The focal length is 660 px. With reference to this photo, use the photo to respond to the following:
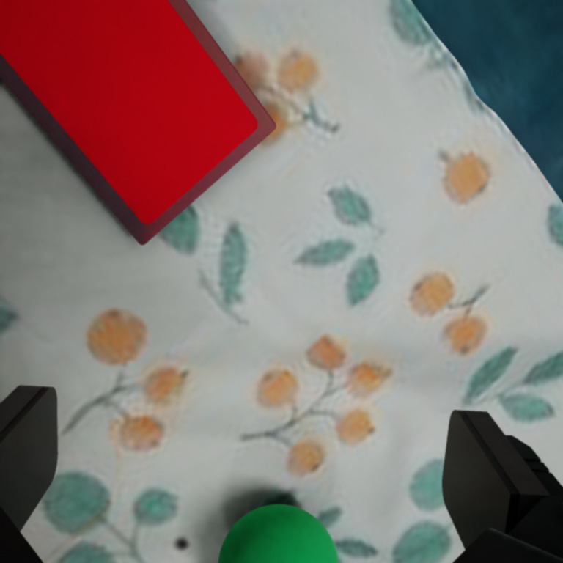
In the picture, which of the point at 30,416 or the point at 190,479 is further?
the point at 190,479

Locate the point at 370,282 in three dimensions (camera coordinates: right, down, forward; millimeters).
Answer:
(45, 1, 337)

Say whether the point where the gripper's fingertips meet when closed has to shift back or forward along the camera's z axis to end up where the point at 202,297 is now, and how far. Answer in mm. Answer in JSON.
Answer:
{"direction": "forward", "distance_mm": 175}

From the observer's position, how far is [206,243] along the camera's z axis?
1.054 feet

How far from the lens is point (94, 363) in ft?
1.068

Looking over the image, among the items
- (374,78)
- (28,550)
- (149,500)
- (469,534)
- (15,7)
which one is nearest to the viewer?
(28,550)

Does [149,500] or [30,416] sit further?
[149,500]

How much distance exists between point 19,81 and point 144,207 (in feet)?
0.241

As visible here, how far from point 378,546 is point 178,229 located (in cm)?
20.8

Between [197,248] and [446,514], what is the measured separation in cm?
20.4

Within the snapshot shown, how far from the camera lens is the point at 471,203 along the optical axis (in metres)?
0.336

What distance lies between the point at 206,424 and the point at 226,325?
2.09 inches

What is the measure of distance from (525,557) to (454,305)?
0.273 metres

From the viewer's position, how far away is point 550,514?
100 mm

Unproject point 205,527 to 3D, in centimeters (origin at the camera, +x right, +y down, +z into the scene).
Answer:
(-4.0, 13.1, 35.3)

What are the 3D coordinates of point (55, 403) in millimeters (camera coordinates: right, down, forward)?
(-49, 26, 143)

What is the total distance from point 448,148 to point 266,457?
0.602ft

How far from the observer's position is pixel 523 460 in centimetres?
11.9

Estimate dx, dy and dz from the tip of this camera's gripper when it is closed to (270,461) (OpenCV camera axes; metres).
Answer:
(0.000, 0.062, 0.199)

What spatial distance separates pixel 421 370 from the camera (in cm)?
35.1

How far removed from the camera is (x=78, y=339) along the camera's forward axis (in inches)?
12.68

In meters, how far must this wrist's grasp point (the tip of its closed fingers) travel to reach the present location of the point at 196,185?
0.171

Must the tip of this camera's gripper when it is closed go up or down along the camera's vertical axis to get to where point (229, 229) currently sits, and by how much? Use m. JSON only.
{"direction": "up", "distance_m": 0.058}

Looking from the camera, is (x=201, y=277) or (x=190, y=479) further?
(x=190, y=479)

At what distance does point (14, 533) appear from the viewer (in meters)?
0.079

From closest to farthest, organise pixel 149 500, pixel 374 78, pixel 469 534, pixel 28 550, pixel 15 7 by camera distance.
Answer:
pixel 28 550
pixel 469 534
pixel 15 7
pixel 374 78
pixel 149 500

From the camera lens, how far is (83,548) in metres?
0.345
